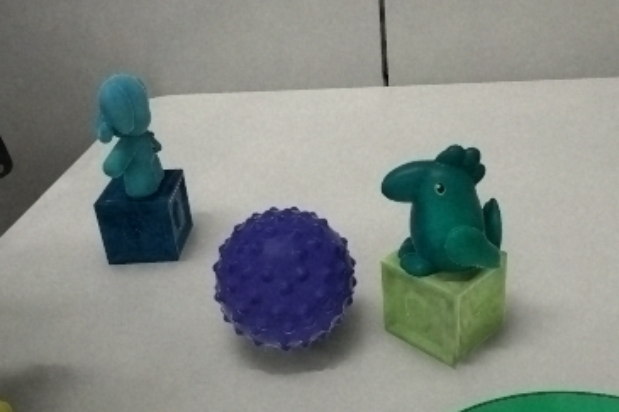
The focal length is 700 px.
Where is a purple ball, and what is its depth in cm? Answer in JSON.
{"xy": [273, 265], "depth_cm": 38.4}
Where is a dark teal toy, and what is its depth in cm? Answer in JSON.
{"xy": [445, 229], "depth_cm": 37.6}
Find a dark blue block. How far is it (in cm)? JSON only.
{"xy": [129, 234], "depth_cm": 51.7}
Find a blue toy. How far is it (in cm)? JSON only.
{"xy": [138, 151], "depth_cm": 49.9}
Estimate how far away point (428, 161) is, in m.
0.38
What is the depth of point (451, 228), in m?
0.38
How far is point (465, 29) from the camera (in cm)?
81.7
